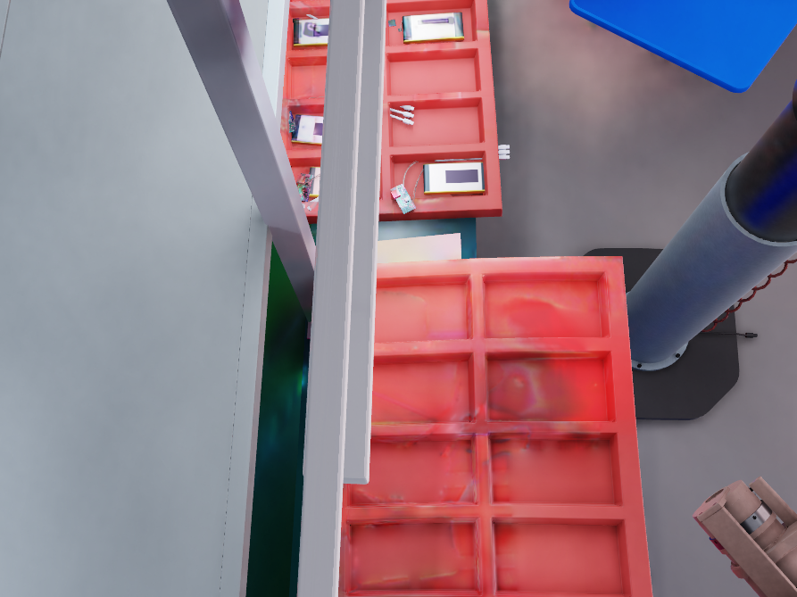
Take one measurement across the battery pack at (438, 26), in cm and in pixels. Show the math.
True size ≈ 12.0 cm
Opposite edges: (398, 30), (463, 25)
Size in the image = √((463 − 398)² + (30 − 25)²) = 65 px
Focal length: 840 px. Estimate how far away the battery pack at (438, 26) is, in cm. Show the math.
Distance from the camera = focal length × true size / size in the image = 840 × 12.0 / 65 = 155.1 cm
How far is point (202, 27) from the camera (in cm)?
63.4
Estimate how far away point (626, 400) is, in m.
1.05
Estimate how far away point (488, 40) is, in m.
1.52
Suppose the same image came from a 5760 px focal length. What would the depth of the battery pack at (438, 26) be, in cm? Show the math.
Distance from the camera = focal length × true size / size in the image = 5760 × 12.0 / 65 = 1063.4 cm
